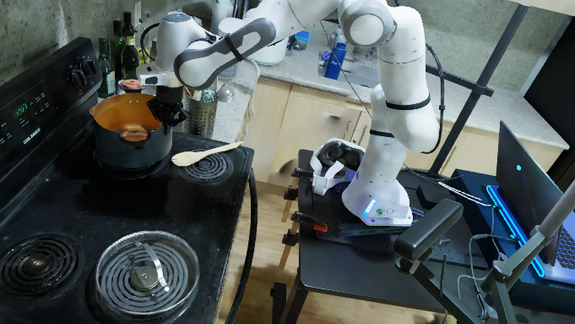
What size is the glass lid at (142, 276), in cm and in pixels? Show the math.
Real size ≈ 22.4 cm
Opposite edges: (101, 297), (194, 251)
Size in pixels = √((194 − 101)² + (297 − 251)²) = 104 px
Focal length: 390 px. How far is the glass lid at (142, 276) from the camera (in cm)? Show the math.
Depth = focal length × real size ÷ size in pixels = 390 × 22.4 ÷ 104 = 84.0 cm
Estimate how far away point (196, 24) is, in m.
0.958
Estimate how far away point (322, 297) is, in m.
2.010
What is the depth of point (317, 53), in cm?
246.0
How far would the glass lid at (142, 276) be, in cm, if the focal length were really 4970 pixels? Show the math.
Depth = focal length × real size ÷ size in pixels = 4970 × 22.4 ÷ 104 = 1070.5 cm
